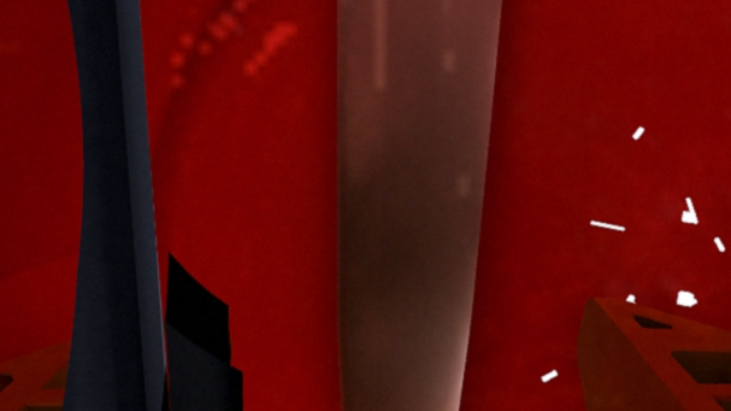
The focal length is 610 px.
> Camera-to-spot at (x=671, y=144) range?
Roughly 12.5 cm.
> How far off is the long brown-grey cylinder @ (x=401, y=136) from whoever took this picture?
10.4 cm, roughly.
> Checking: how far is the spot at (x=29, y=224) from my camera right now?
It's 11.7 cm away.
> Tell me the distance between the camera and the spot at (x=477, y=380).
14.4 cm from the camera.
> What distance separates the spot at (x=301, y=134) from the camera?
Roughly 13.8 cm.
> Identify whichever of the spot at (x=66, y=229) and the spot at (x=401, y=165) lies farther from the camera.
The more distant is the spot at (x=66, y=229).
